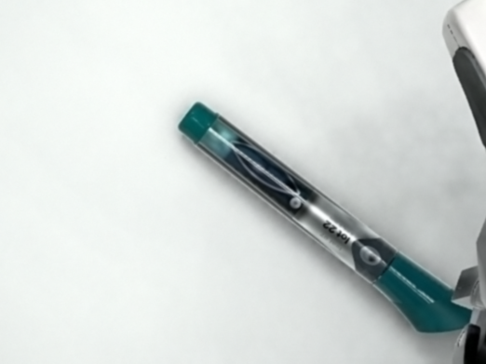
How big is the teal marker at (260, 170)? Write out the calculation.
Real size ≈ 9.6 cm
Endpoints: (186, 112), (386, 268)
Size in pixels = sqrt((386 - 186)^2 + (268 - 112)^2) = 254 px
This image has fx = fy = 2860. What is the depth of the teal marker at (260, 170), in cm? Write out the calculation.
Depth = focal length * real size / size in pixels = 2860 * 9.6 / 254 = 108.1 cm
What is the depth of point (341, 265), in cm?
109.8
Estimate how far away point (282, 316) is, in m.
1.091
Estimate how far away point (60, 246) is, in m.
1.079
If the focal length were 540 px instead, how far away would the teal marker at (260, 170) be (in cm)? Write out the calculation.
Depth = focal length * real size / size in pixels = 540 * 9.6 / 254 = 20.4 cm
